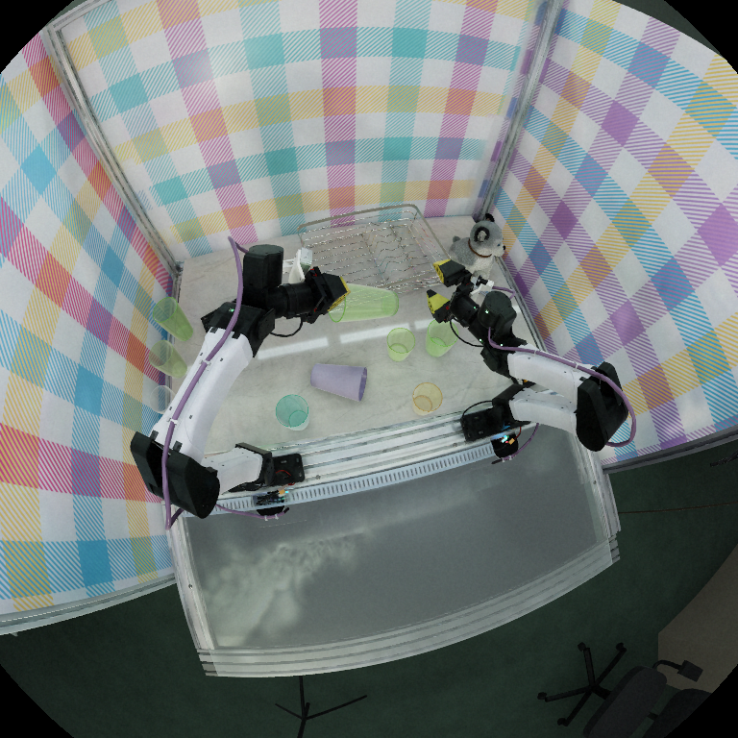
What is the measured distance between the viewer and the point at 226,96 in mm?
550

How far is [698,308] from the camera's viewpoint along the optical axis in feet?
1.338

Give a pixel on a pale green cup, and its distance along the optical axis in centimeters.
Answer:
[177,364], 77.9 centimeters

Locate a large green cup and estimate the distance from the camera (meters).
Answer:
[360,308], 0.643 meters

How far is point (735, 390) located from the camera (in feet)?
1.100

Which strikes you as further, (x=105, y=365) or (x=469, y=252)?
(x=469, y=252)

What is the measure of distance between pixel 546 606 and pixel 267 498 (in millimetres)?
1589

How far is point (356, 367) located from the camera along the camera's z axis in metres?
0.794

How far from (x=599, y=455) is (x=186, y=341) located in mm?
1300

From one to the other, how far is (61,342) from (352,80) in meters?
0.898

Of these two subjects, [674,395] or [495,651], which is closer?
[674,395]

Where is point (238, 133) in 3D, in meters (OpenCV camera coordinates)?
(-0.348, -0.631, 0.662)

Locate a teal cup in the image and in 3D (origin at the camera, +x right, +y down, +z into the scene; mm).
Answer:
(291, 415), at (-198, 119, 810)

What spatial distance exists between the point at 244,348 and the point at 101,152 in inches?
30.00

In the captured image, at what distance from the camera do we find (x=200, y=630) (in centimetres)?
57.3

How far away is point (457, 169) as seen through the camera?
3.080 feet

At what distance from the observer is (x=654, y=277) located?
1.660 feet

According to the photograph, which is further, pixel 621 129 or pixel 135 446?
pixel 621 129

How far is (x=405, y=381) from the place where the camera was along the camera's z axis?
0.863 meters

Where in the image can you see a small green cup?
(399, 340)

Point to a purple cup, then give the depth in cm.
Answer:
(347, 378), 77.4 cm

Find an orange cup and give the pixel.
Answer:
[429, 395]

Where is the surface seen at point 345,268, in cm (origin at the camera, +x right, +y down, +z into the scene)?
(-7.5, -31.9, 100.0)
